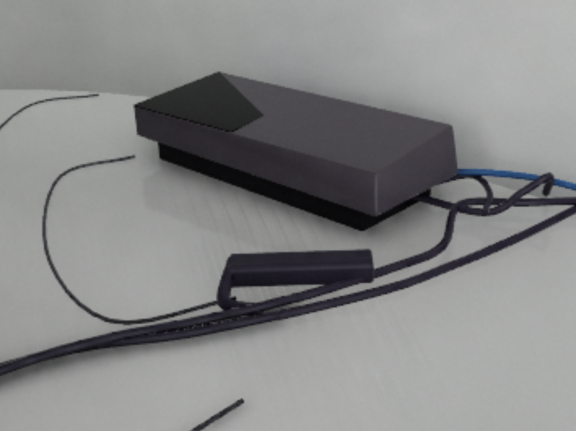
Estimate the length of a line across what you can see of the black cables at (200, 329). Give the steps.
True size: about 12.3 cm
Opposite edges: (75, 352), (279, 315)
Size in the image = sqrt((279 - 75)^2 + (352 - 315)^2) = 207 px
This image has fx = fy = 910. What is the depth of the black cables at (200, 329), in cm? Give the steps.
Depth = focal length * true size / size in the image = 910 * 12.3 / 207 = 54.1 cm
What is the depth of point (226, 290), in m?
0.576
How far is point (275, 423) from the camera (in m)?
0.475
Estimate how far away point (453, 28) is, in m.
0.740
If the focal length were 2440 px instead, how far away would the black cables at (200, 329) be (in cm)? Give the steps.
Depth = focal length * true size / size in the image = 2440 * 12.3 / 207 = 145.0 cm
